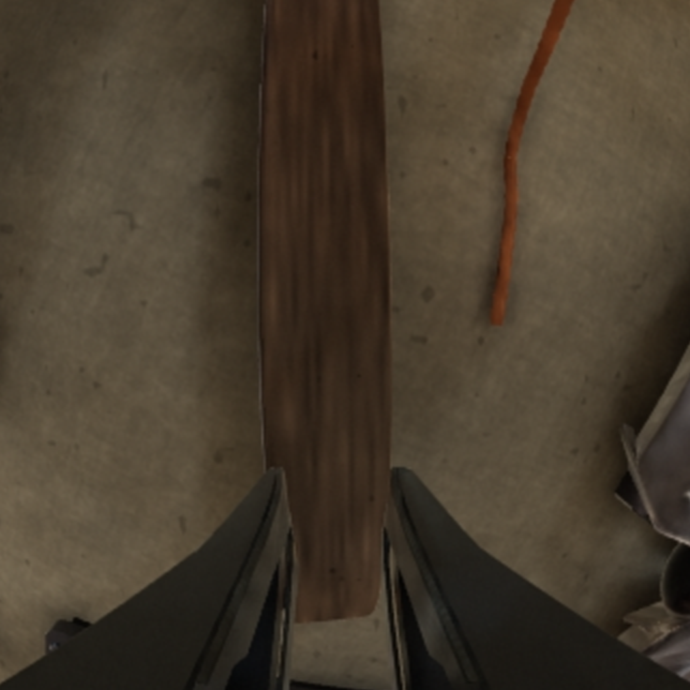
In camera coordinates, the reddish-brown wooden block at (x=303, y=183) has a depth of 5 in.
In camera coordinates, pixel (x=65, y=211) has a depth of 7 in.
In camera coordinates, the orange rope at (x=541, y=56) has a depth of 5 in.
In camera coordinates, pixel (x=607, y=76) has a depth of 7 in.
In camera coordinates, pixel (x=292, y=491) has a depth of 6 in.
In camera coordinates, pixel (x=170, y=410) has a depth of 8 in.
